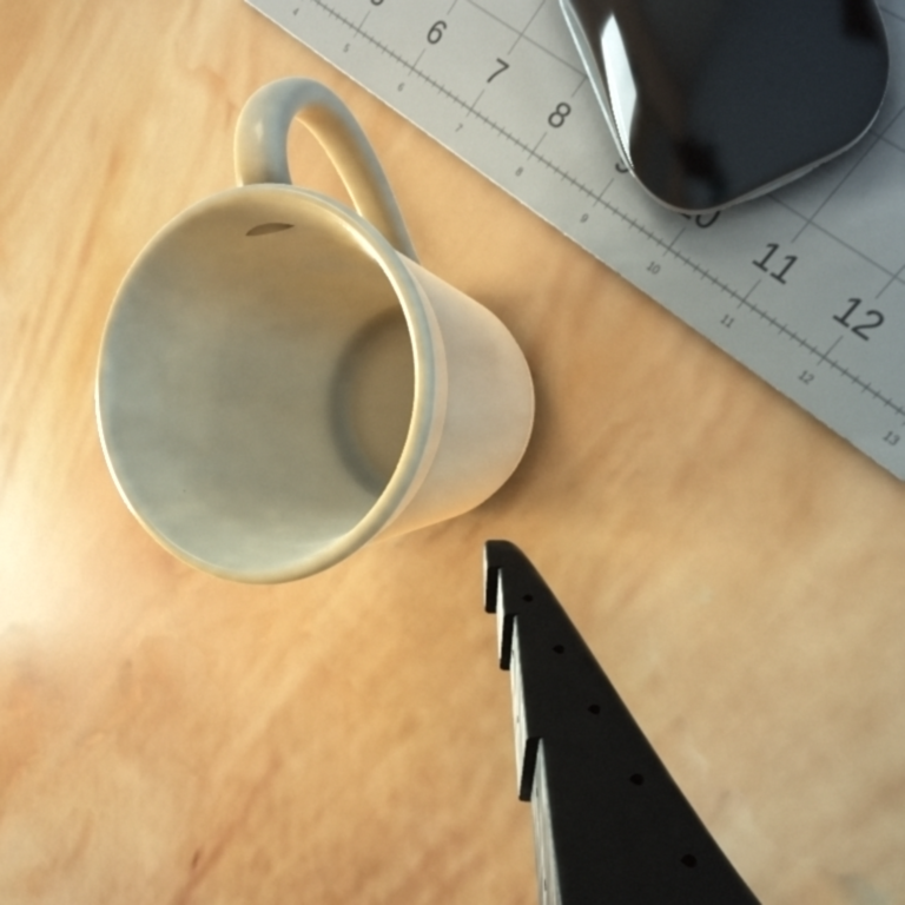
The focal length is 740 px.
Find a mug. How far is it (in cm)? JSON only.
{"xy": [348, 431], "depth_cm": 24.0}
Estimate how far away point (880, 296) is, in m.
0.19
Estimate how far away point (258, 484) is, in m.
0.19
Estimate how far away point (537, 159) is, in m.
0.22
